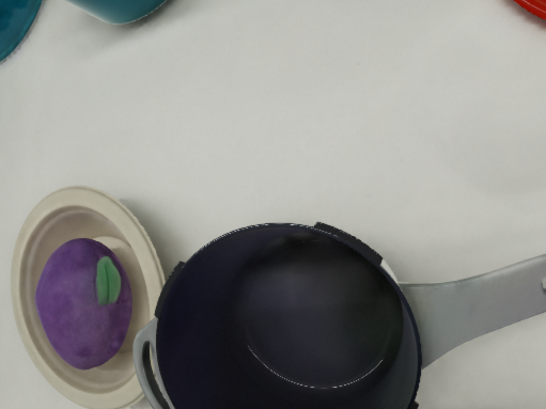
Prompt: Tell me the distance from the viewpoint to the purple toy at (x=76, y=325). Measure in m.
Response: 0.231 metres.

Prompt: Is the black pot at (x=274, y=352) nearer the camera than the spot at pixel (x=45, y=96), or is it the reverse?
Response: Closer: the black pot at (x=274, y=352)

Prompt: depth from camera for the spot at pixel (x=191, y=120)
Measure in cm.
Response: That's 27.7 centimetres.

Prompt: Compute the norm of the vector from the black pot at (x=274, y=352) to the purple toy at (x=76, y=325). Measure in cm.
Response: ~12.4 centimetres

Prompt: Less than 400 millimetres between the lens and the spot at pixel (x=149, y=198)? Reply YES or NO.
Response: YES

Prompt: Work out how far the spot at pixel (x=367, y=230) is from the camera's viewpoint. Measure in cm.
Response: Maybe 23.4 centimetres.

